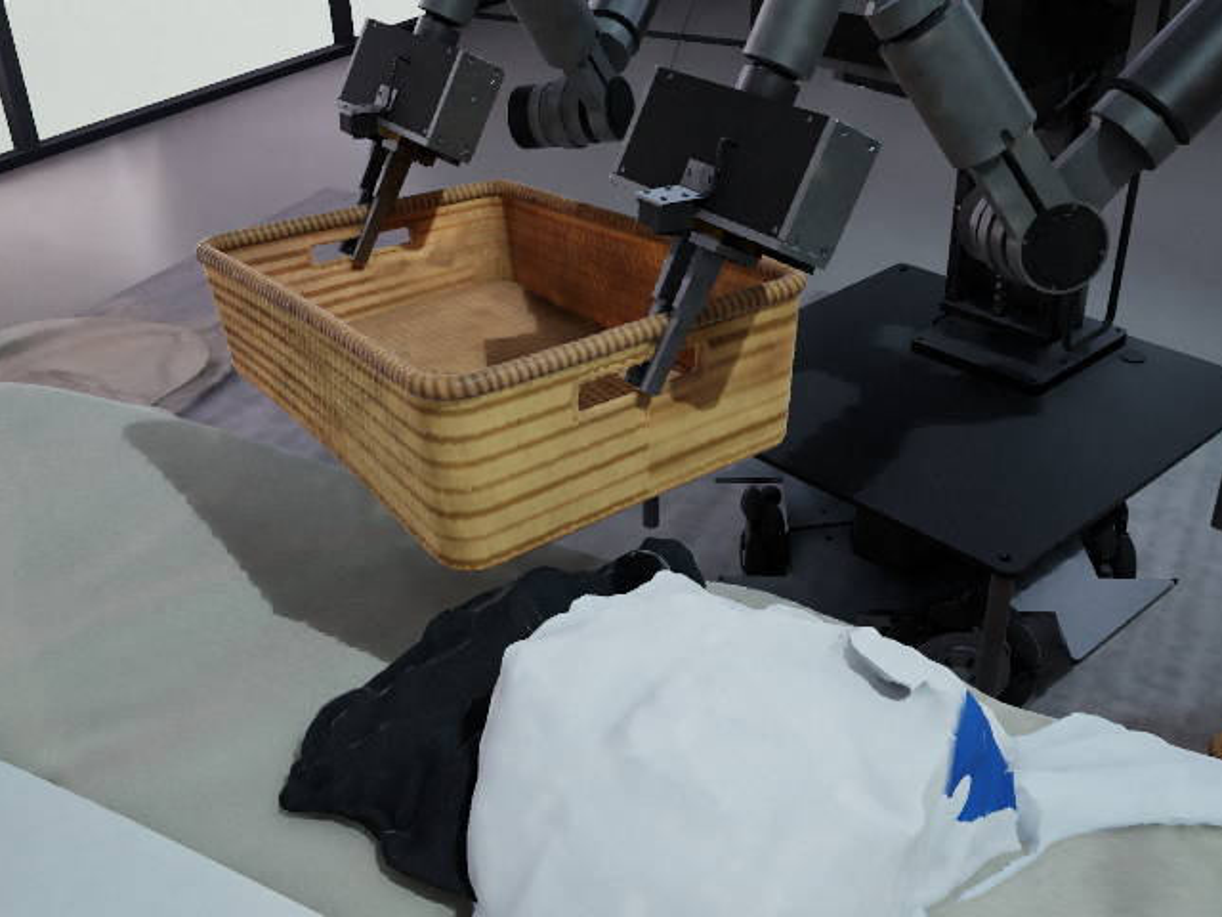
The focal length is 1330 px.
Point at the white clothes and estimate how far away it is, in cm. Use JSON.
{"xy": [833, 774], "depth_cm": 65.9}
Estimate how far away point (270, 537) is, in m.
1.050
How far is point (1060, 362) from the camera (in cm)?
146.9
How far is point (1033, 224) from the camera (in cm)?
86.5
